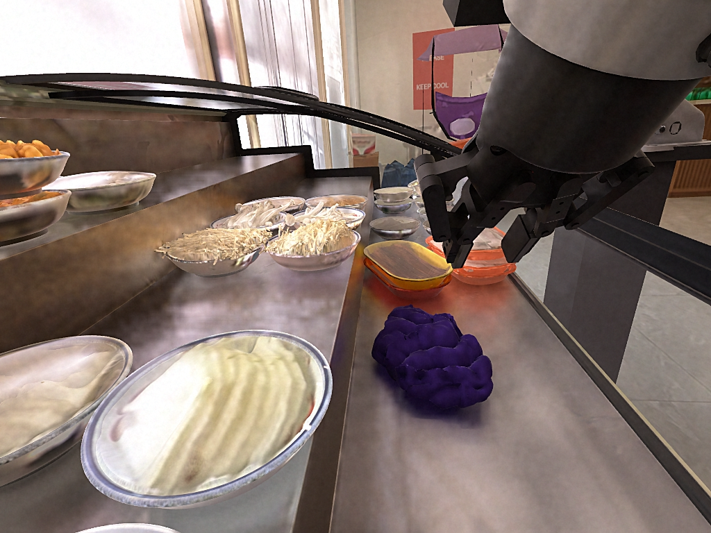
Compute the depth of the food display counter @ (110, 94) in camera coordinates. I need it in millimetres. about 636 mm
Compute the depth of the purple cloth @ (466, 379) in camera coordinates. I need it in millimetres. about 358 mm
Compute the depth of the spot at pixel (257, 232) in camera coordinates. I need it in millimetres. about 485 mm
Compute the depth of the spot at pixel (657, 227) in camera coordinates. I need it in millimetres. about 315 mm
